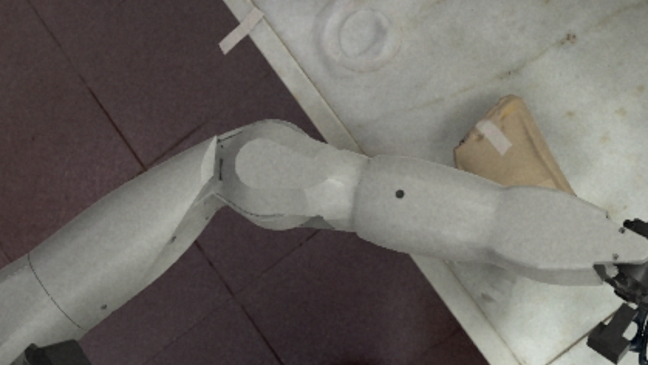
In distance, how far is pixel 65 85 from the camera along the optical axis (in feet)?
12.551

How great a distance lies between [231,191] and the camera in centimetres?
230.7

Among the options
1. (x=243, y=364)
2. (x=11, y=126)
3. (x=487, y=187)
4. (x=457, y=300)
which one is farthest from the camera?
(x=11, y=126)

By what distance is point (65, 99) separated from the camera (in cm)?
381.8

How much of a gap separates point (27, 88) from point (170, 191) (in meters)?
1.584

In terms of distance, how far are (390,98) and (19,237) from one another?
1.291m

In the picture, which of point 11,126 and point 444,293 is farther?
point 11,126

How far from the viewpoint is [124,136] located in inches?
148.35

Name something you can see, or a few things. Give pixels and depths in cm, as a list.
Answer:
- tape strip [226,45]: 275.9 cm

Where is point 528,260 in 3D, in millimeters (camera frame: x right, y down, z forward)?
(219, 84, 2191)

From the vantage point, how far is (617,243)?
2.168m

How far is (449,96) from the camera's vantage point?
265.5cm

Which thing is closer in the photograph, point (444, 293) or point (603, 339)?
point (603, 339)

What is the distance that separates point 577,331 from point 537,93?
0.316 meters

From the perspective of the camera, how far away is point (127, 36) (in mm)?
3818

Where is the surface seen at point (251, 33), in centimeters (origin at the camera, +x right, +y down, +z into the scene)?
(-9.7, -20.0, 274.5)

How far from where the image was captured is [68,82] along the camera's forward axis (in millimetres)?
3825

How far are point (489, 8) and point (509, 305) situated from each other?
397 mm
